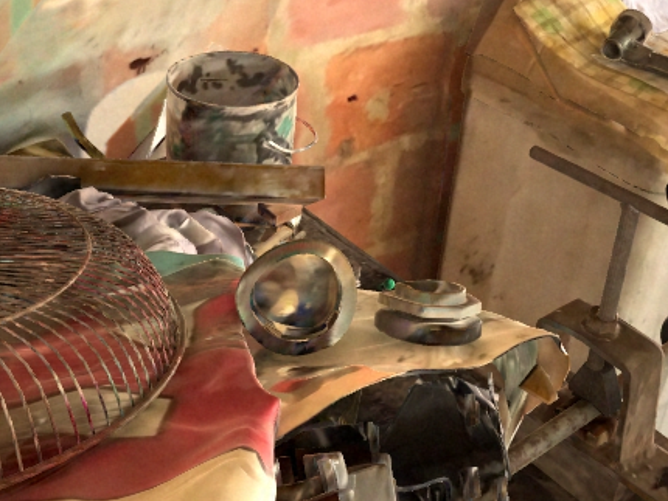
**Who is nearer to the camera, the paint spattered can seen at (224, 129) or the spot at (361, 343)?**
the spot at (361, 343)

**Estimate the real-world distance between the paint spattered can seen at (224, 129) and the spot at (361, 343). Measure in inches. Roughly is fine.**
about 22 inches

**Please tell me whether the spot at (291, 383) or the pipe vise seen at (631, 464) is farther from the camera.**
the pipe vise seen at (631, 464)

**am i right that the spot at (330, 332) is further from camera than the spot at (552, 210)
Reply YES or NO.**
NO

